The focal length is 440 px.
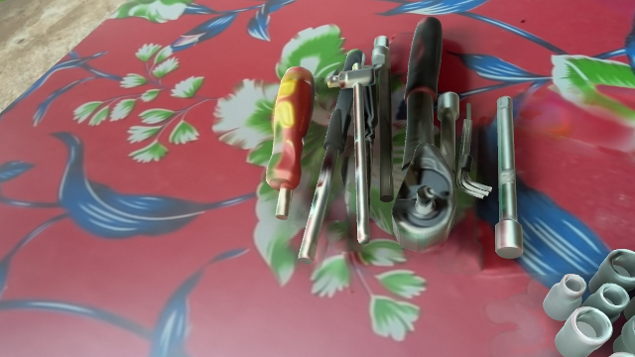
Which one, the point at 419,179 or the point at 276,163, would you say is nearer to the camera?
the point at 419,179

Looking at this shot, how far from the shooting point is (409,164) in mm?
208

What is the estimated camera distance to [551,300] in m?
0.163

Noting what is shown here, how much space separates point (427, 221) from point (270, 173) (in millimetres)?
80

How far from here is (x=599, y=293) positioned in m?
0.150

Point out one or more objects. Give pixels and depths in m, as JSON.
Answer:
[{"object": "ratchet wrench", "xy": [417, 230], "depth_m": 0.182}, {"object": "metal bar", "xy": [386, 170], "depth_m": 0.217}, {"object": "steel socket", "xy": [563, 305], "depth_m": 0.159}, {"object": "metal rod", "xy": [321, 198], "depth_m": 0.212}]

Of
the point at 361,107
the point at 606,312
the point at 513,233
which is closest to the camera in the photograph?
the point at 606,312

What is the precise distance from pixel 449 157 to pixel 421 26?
3.73 inches

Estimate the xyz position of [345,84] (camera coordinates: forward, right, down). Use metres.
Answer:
(0.247, 0.016, -0.053)

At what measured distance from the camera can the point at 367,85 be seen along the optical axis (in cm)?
24.8

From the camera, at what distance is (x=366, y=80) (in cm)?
24.4

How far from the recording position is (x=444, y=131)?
224mm

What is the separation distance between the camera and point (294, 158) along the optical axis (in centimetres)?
22.3

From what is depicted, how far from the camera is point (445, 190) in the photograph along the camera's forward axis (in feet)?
0.628

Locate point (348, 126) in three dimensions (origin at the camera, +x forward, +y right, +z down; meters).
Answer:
(0.240, 0.017, -0.028)

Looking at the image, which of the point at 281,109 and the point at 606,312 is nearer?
the point at 606,312

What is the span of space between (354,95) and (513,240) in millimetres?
111
